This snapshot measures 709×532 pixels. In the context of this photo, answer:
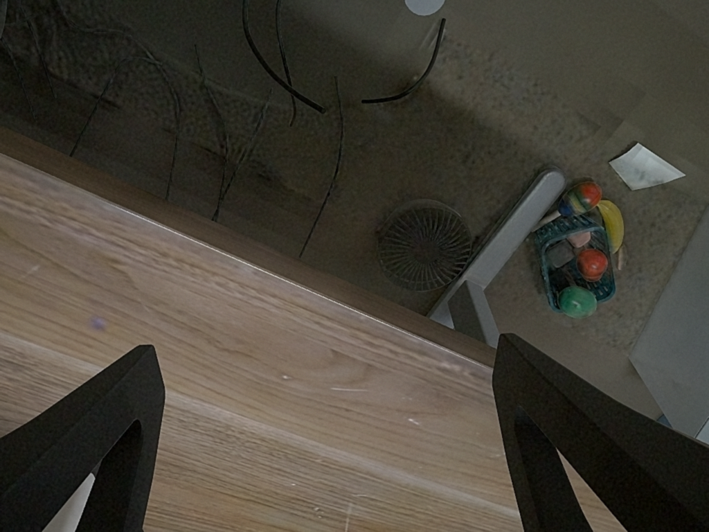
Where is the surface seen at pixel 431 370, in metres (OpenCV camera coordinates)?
(0.047, 0.064, 0.354)

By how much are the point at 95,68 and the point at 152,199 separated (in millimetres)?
930

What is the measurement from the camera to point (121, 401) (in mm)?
96

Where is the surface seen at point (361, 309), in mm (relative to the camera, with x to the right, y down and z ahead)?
(4, 25, 328)

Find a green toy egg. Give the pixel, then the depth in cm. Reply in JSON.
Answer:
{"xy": [584, 302], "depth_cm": 125.3}

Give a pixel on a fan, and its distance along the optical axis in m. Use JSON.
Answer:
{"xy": [423, 228], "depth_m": 1.240}

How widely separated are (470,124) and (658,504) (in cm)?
117.0

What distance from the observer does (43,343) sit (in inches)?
12.99

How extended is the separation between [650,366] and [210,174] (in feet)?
3.831

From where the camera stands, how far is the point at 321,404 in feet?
1.203

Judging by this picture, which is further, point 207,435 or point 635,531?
point 207,435

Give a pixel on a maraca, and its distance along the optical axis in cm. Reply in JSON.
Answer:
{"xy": [588, 195], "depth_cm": 120.7}

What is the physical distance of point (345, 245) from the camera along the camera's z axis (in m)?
1.322

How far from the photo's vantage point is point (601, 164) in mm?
1233

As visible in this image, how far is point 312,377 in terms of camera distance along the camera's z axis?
0.353 metres

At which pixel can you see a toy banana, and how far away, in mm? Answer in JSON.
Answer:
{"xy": [608, 210], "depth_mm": 1258}

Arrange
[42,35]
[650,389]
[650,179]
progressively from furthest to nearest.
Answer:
[650,389], [650,179], [42,35]

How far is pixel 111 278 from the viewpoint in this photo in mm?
307

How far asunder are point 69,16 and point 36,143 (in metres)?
0.909

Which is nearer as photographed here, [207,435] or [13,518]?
[13,518]

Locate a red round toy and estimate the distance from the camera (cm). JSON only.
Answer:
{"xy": [596, 260], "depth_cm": 122.8}

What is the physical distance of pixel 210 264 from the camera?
304 millimetres
